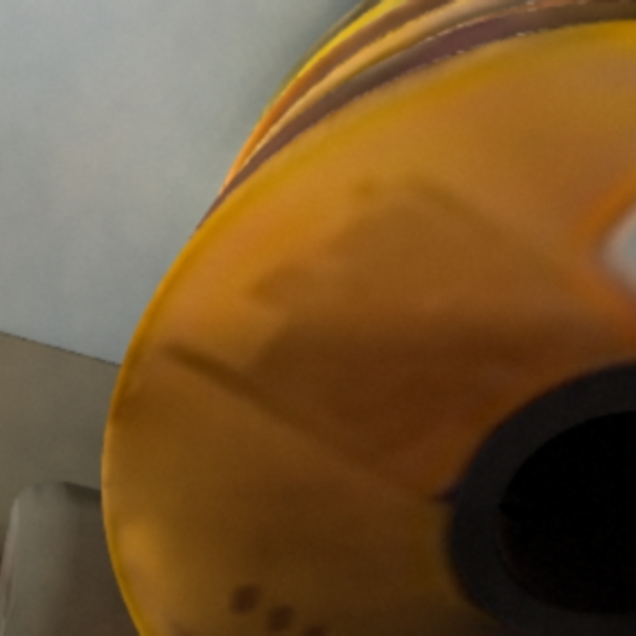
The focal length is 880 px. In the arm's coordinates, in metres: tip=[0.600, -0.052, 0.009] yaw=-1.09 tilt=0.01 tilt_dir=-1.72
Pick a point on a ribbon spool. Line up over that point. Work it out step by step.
Ribbon spool: at (338, 54)
Going straight down, the gripper lands at: (321, 519)
Error right in the picture: about 0.002 m
Error up in the picture: about 0.047 m
Picture right, in the arm's axes = (cos(yaw), sin(yaw)) = (cos(-1.09), sin(-1.09)) = (0.462, -0.887)
Picture up, in the arm's axes = (-sin(yaw), cos(yaw)) = (0.887, 0.462)
Move = error right * picture right + error up * picture up = 0.002 * (0.462, -0.887) + 0.047 * (0.887, 0.462) = (0.043, 0.020) m
Goal = tip + move = (0.600, -0.052) + (0.043, 0.020) = (0.643, -0.032) m
Length of the move = sqrt(0.043^2 + 0.020^2) = 0.047 m
Lined up before moving (within 0.02 m)? 0.047 >= 0.02, so no
